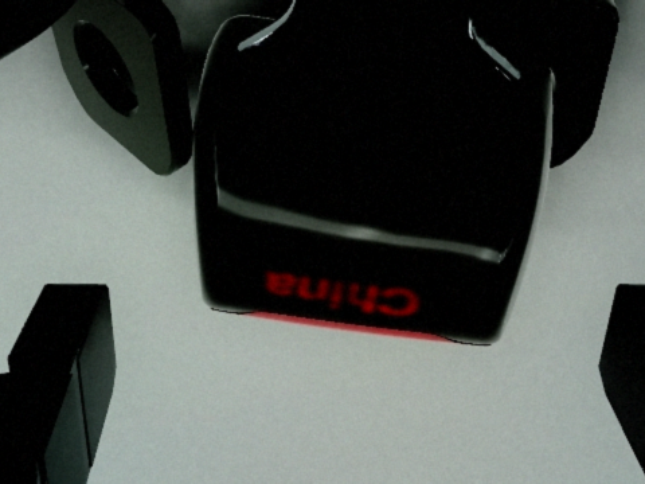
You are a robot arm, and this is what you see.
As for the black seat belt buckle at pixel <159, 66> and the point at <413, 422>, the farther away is the point at <413, 422>.
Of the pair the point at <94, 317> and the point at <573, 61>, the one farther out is the point at <573, 61>.
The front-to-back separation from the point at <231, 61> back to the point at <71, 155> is 3.3 centimetres.
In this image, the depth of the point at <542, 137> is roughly 11.3 centimetres.
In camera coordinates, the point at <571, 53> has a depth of 13.2 centimetres.
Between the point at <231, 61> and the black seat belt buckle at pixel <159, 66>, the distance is 1.1 centimetres.
